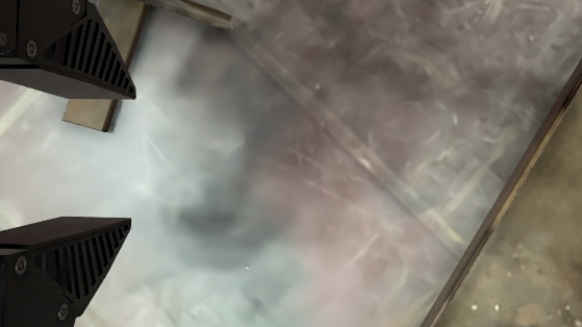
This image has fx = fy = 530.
How far does the hand have to reach forward to get level with the spot at 553,245? Say it as you would aloud.

Two inches.

aligned with the spot at 121,286 within 1 inch? Return a boolean.

False

Which way in the onboard image, up or down, gets the tool pointing at the spot at 553,245?

Down.

I'm the arm. In my wrist camera, how far is the spot at 390,257 above or below where I'm pointing? Say it as you would aloud.

Two inches down.

Suppose you drive the end effector forward by 2 inches. Would you still come up short of the spot at 121,286? Return a boolean.

True

Is the spot at 553,245 on the left or right of the gripper as seen in the photo?

Right.

